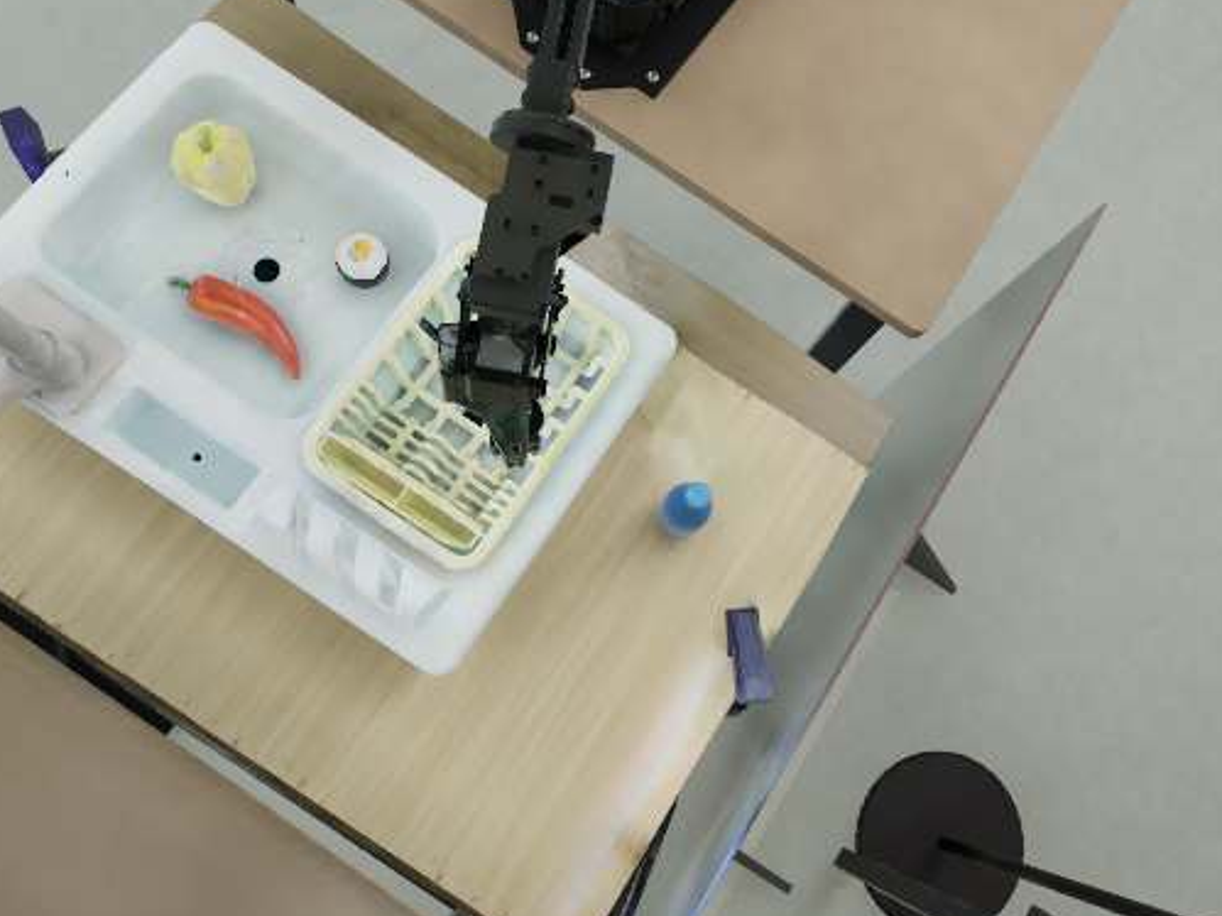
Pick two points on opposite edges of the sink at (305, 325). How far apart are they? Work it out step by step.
Physical span ≈ 26.1 cm
Opposite edges: (183, 507), (418, 157)
Apparent span = √((418 - 183)² + (507 - 157)²) = 422 px
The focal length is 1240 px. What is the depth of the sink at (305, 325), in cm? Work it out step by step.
Distance from the camera = focal length · physical span / apparent span = 1240 · 26.1 / 422 = 76.7 cm
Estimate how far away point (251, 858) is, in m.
0.691
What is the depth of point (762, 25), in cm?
102.0
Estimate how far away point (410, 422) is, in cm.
80.3
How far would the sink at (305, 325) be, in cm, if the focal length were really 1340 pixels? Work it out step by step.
Distance from the camera = focal length · physical span / apparent span = 1340 · 26.1 / 422 = 82.9 cm
